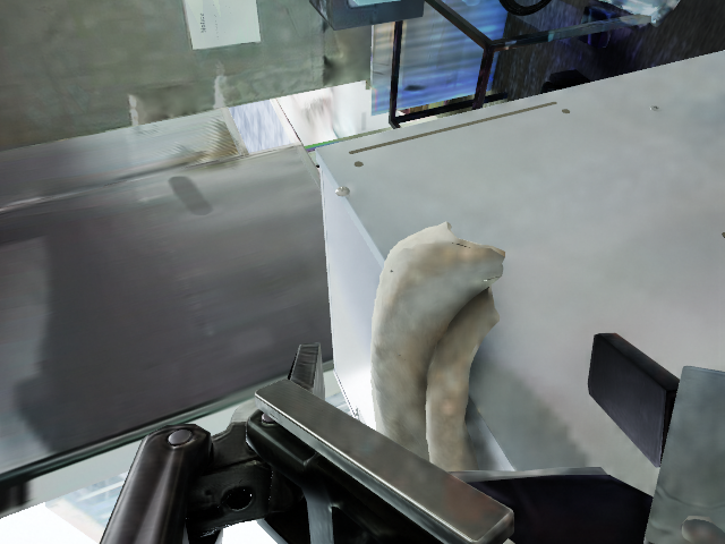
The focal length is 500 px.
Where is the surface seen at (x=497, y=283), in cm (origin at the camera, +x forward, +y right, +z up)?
(23.2, 6.2, -0.5)

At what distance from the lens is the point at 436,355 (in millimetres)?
198

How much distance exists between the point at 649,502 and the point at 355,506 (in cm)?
5.1

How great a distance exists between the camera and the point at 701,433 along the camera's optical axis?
0.087m

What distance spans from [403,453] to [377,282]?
190mm

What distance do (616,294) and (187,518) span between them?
0.200m

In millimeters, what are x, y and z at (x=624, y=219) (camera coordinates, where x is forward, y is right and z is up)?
(262, 136, 27)

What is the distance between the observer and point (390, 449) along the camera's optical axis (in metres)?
0.079

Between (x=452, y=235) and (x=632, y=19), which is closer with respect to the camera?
(x=452, y=235)

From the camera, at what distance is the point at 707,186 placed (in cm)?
28.0

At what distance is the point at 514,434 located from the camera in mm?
184

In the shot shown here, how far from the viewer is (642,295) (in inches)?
8.97

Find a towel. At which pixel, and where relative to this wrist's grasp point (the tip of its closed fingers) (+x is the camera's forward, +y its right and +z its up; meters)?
[429,380], offset (0.028, -0.003, -0.019)

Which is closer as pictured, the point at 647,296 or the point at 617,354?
the point at 617,354

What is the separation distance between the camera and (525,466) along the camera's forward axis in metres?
0.176

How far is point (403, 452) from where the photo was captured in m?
0.078

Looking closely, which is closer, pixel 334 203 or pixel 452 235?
pixel 452 235

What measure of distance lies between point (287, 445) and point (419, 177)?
21.1 cm
